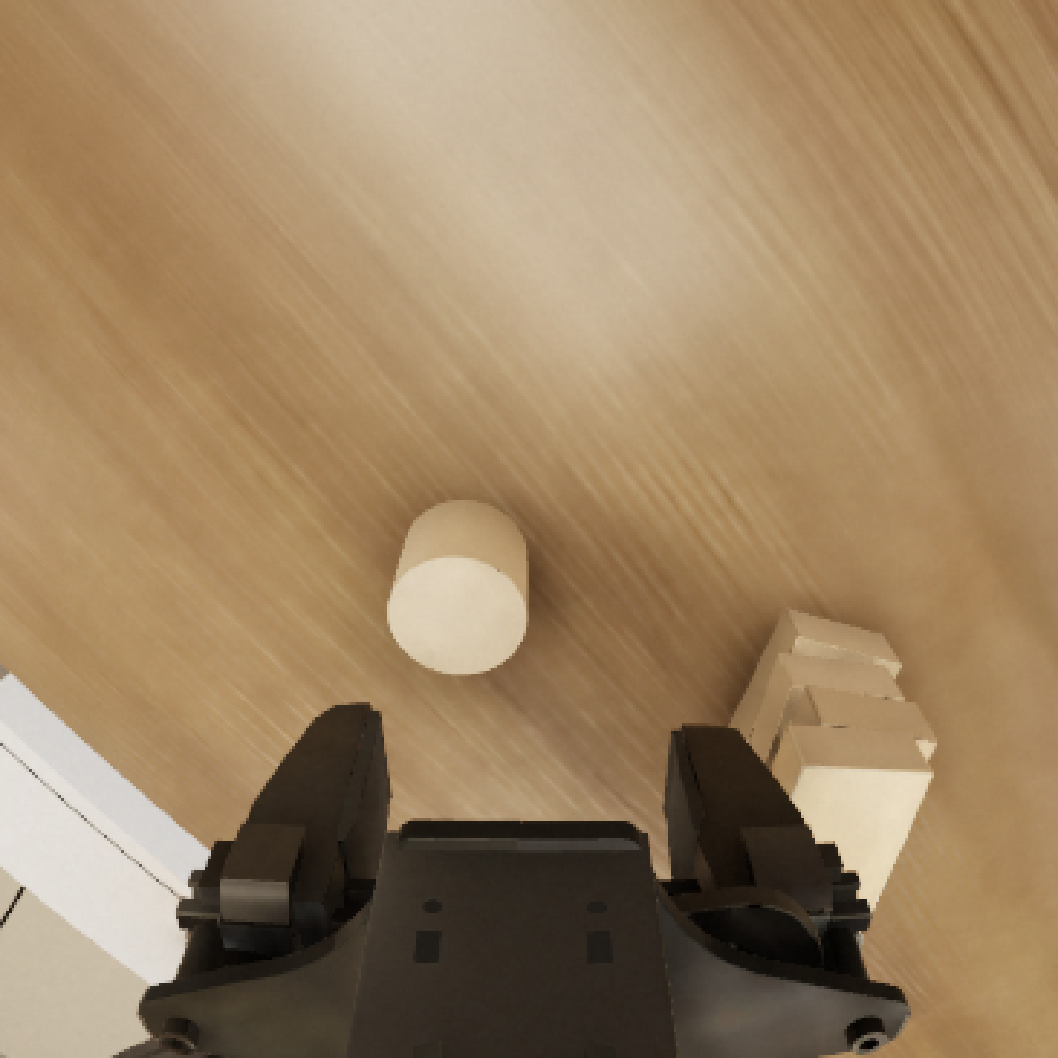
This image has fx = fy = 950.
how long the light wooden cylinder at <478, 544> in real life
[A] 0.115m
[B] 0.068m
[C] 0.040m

C

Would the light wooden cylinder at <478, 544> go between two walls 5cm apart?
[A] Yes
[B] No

A

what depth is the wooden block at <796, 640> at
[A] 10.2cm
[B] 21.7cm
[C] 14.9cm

B

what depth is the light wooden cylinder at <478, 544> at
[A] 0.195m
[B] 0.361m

A

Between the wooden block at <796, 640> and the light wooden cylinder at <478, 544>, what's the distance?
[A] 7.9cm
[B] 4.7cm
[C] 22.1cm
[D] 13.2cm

A

